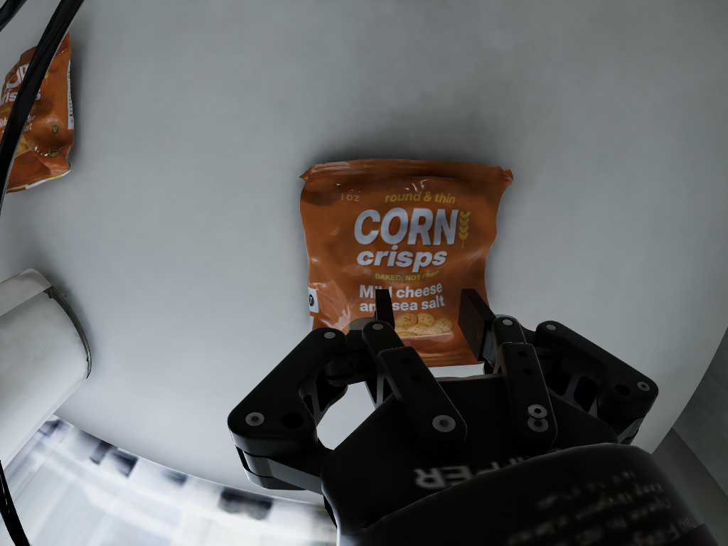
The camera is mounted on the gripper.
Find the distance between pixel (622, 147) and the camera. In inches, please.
8.0 in
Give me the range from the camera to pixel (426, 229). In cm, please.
19.3 cm
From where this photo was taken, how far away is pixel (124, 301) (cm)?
25.1 cm
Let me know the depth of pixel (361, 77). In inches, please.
7.6 in
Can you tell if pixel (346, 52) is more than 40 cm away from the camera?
no
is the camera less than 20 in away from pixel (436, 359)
yes
